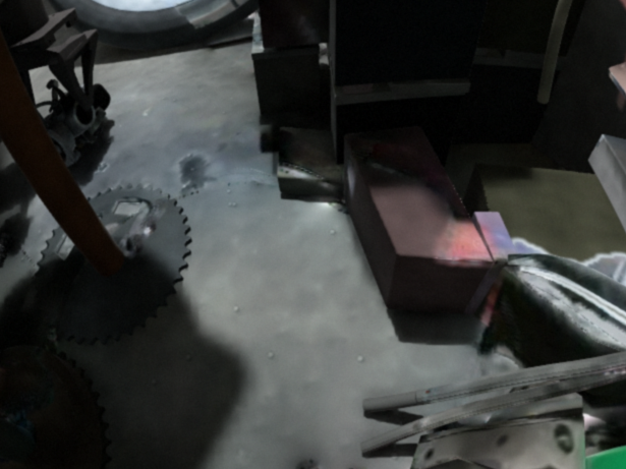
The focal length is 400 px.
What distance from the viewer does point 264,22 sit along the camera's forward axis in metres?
0.317

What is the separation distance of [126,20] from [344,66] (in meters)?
0.417

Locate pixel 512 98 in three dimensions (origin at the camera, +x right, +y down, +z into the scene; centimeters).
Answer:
(18.3, -12.8, 32.3)

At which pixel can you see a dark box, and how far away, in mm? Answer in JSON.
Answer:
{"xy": [408, 221], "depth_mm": 230}

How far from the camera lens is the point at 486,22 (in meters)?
0.262

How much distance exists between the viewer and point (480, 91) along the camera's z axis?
1.044 feet

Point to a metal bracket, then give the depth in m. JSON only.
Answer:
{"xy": [559, 447], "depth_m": 0.163}

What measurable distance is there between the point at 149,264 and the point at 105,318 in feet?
0.187

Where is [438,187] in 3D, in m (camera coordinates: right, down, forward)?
(0.080, -0.030, 0.244)

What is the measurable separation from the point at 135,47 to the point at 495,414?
624 mm

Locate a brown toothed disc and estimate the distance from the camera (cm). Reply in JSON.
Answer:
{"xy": [43, 432], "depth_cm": 21.9}

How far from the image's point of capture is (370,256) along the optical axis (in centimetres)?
28.7

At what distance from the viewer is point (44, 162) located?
0.675 feet

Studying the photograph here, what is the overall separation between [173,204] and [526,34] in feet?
1.106

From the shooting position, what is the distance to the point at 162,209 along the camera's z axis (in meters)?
0.338

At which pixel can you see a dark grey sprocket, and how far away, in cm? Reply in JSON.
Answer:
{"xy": [92, 289], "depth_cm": 29.3}

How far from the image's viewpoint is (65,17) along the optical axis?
0.964 ft

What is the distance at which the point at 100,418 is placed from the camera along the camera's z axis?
235 mm

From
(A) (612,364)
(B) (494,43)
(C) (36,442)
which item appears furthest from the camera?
(B) (494,43)

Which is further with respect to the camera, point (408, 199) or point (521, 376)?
point (408, 199)
